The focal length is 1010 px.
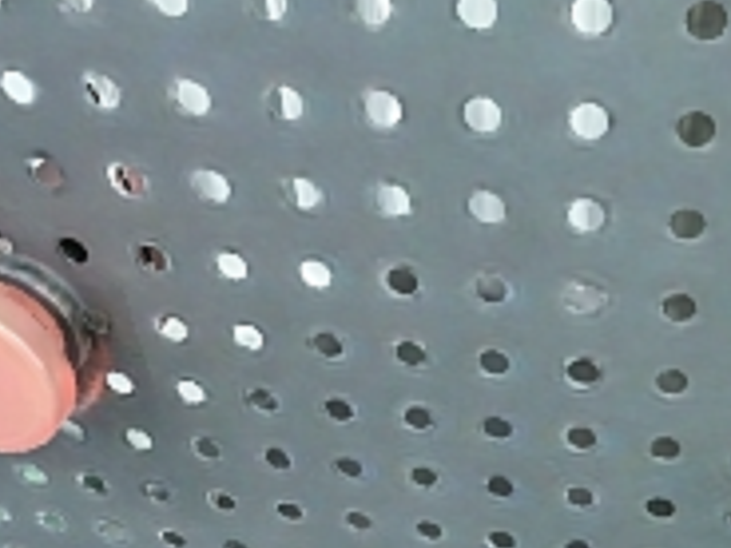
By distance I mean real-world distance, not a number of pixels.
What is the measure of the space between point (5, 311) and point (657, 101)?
0.118 meters

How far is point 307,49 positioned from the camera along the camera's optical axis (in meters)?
0.160

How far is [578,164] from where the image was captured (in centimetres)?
15.5

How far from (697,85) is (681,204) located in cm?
1.9

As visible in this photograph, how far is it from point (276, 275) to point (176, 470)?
0.064 m

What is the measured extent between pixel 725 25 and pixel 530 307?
0.184 feet

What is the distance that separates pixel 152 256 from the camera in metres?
0.231

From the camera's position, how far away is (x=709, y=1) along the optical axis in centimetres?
14.0

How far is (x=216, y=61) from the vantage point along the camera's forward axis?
0.166 meters

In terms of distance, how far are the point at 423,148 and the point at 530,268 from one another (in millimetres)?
27

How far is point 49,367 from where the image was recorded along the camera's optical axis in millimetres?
191

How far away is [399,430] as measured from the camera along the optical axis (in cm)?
19.9

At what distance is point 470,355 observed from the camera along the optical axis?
0.183 metres

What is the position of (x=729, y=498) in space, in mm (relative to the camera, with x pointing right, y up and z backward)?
(69, -42, -182)

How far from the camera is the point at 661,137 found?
0.487 ft

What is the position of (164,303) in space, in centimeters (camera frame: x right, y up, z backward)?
(-3.7, -0.6, -19.9)

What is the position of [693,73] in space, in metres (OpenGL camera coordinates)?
(0.047, 0.028, -0.142)

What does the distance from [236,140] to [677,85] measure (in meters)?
0.072
